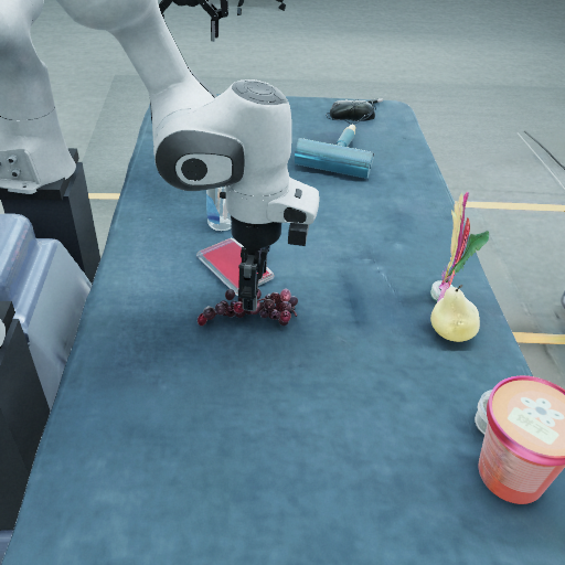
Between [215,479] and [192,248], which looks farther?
[192,248]

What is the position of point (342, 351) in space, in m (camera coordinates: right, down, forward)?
(0.096, 0.110, 0.948)

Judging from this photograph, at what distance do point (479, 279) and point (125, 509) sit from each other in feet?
2.389

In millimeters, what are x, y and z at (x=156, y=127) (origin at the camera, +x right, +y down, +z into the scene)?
(-163, -200, 764)

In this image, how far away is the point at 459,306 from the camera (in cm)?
93.2

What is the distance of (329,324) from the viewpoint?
991 millimetres

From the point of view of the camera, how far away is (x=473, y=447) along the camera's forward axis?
32.54 inches

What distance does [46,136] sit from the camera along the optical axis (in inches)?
46.44

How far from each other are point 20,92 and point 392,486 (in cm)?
94.1

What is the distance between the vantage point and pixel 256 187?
782 millimetres

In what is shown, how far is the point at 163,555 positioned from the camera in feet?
2.272

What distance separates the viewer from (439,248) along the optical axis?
1165 millimetres

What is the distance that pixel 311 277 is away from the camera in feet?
3.543

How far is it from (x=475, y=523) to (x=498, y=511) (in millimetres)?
38

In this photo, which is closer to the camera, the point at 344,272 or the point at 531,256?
the point at 344,272

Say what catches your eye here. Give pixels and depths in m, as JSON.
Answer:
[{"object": "colorful decoration", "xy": [458, 246], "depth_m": 0.994}, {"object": "black computer mouse", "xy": [337, 112], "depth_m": 1.548}, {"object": "dark red grapes", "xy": [285, 299], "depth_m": 0.979}, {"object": "yellow pear", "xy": [462, 317], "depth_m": 0.937}]

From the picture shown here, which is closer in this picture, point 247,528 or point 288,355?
point 247,528

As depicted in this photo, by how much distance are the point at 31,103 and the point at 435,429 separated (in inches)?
36.52
